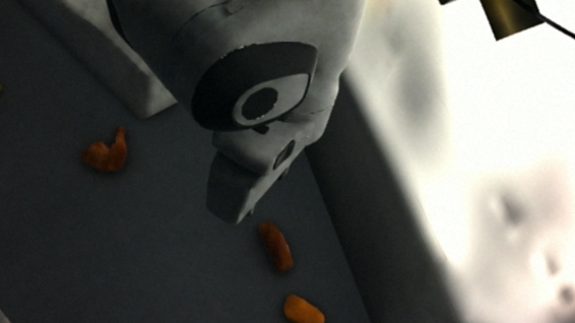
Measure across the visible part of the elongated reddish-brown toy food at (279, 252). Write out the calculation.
Real size ≈ 6.4 cm
Edges: (265, 222), (287, 269)
Size in pixels = √((287 − 265)² + (269 − 222)²) = 52 px
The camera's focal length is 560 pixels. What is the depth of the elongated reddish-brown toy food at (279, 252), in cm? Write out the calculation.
Distance from the camera = focal length × real size ÷ size in pixels = 560 × 6.4 ÷ 52 = 68.9 cm
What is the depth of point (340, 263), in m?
0.685
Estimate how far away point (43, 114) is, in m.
0.718
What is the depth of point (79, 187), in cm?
66.5
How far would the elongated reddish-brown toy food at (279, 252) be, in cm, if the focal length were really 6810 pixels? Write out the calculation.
Distance from the camera = focal length × real size ÷ size in pixels = 6810 × 6.4 ÷ 52 = 838.2 cm
